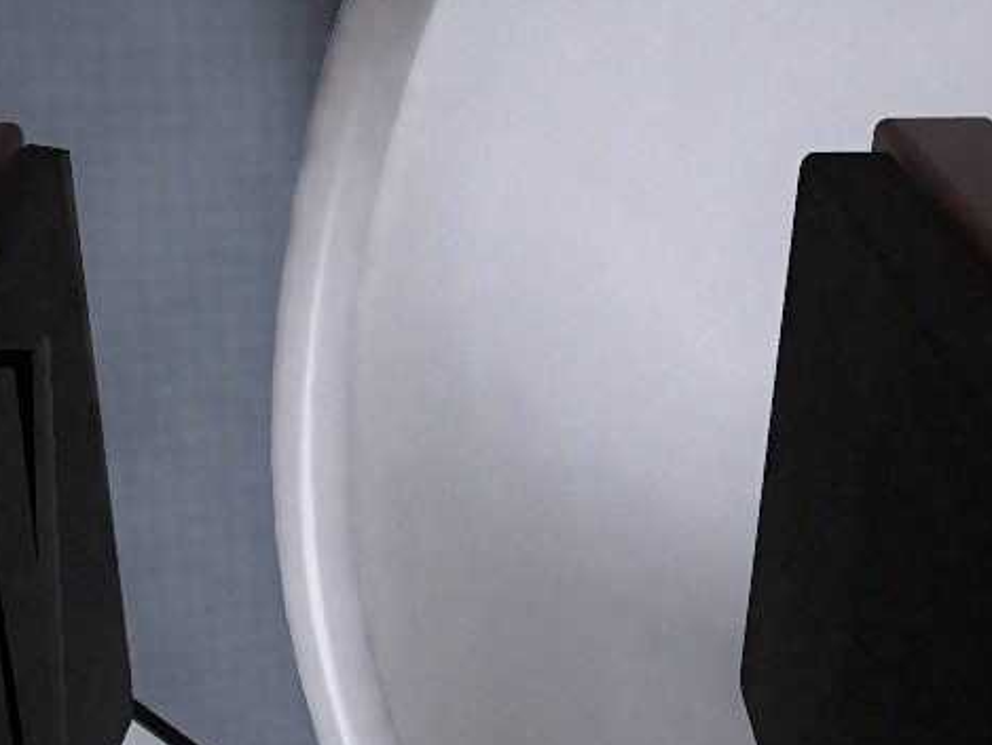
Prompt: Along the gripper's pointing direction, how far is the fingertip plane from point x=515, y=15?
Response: ~2.0 inches.

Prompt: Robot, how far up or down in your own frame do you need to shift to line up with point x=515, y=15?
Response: Up by 0.2 inches.

